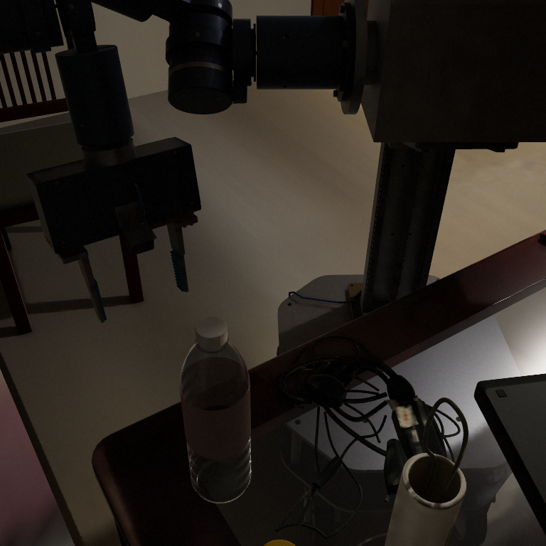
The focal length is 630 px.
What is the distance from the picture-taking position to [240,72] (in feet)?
2.939

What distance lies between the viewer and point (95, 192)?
0.617 m

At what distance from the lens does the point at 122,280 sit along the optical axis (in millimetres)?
2261

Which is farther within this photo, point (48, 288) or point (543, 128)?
point (48, 288)

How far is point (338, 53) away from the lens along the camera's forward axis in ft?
2.886

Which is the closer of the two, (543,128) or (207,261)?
(543,128)

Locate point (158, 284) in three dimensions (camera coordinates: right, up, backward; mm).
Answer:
(-410, -42, -2245)

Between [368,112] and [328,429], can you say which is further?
[368,112]

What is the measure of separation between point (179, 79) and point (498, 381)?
0.595 meters

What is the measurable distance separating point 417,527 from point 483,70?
24.57 inches

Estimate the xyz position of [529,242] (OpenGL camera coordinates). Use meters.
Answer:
(0.458, 0.054, -1.124)

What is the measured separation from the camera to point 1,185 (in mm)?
1786

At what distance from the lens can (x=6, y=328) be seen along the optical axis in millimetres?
2064

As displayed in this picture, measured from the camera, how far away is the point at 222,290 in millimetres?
2225

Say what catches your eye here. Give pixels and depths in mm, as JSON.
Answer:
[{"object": "clear plastic bottle", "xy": [212, 414], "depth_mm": 611}, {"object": "black power adapter", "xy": [402, 416], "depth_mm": 780}]

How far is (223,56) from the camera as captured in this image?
2.929 feet

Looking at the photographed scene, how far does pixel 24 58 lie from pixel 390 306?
1.570 m

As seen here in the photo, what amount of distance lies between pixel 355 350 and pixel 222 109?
1.336 ft
